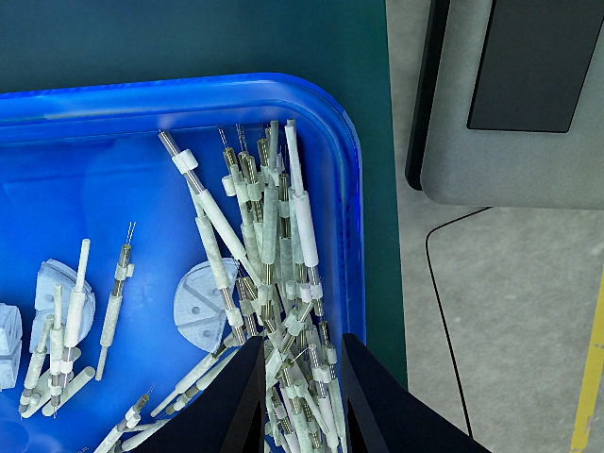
- the white rod @ column 111, row 314 depth along approach from the jaw tips (meters): 0.06
- jaw tip to the point at column 112, row 75 distance (meters): 0.10
- fingertips to the point at column 57, row 65 (meters): 0.12
- the white rod @ column 111, row 314 lateral side vs the fingertips: left
